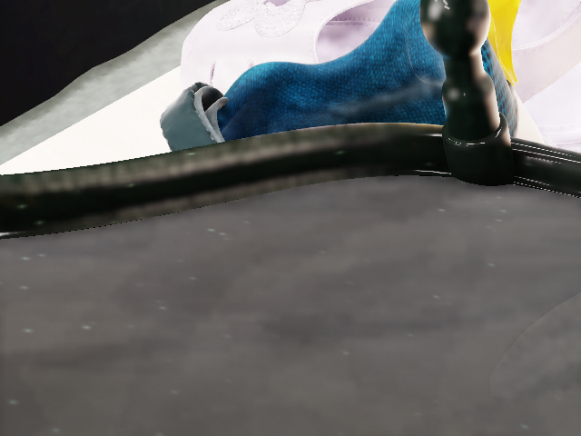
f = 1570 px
**Between the spot at pixel (240, 386) and the spot at pixel (253, 172), which is at greater depth?**
The spot at pixel (253, 172)

**The spot at pixel (332, 206) is how far from the camera? Roughly is fine.**
0.36 metres

**I want to know how far the spot at pixel (49, 184) is from the spot at pixel (332, 206). Roughly is fine.**
0.07 metres

**How far is the spot at pixel (54, 245) from me, looking through this camera? Roughly is fine.**
0.31 metres

**How far would I have to move to get from the spot at pixel (289, 218) to the spot at pixel (240, 386) in a straight line? Roughly is fine.**
0.08 metres

